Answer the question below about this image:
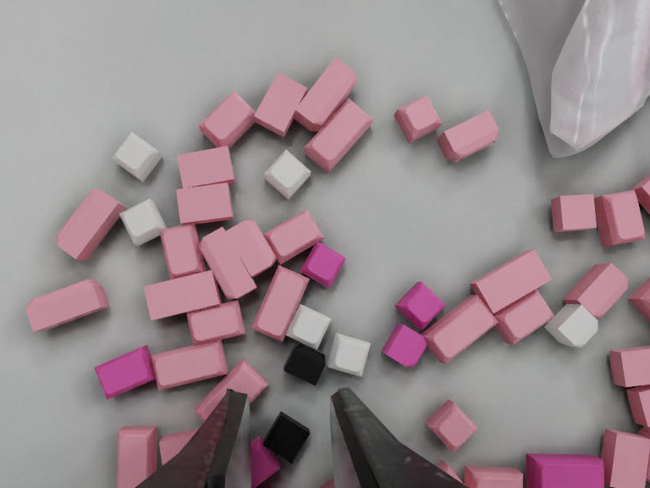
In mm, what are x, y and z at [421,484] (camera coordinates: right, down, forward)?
(13, 33, 89)

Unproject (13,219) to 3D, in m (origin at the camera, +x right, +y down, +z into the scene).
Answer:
(-0.077, -0.006, 0.157)

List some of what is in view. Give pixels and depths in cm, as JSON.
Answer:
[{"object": "black brick", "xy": [302, 365], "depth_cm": 15.1}, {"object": "pink block", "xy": [102, 205], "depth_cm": 15.0}, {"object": "white brick", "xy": [564, 327], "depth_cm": 15.6}, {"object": "black block", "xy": [293, 435], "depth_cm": 15.0}, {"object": "pink brick", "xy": [229, 266], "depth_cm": 15.1}]

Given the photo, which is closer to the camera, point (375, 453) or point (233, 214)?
point (375, 453)

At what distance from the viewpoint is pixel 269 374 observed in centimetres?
15.8

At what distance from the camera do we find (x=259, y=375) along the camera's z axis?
0.154m

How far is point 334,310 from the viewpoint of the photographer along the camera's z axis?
0.161 metres

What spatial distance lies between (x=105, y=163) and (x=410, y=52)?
0.083m

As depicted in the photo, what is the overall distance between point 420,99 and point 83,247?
0.288 ft

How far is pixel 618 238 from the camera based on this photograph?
0.523 feet

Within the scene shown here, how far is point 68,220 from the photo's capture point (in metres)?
0.151

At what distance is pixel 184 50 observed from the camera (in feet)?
0.536

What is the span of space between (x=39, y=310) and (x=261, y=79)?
78 mm

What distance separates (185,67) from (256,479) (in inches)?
4.01

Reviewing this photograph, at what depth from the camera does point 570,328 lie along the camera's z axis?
6.13 inches

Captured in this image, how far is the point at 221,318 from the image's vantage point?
0.151 m

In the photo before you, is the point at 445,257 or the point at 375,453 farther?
the point at 445,257
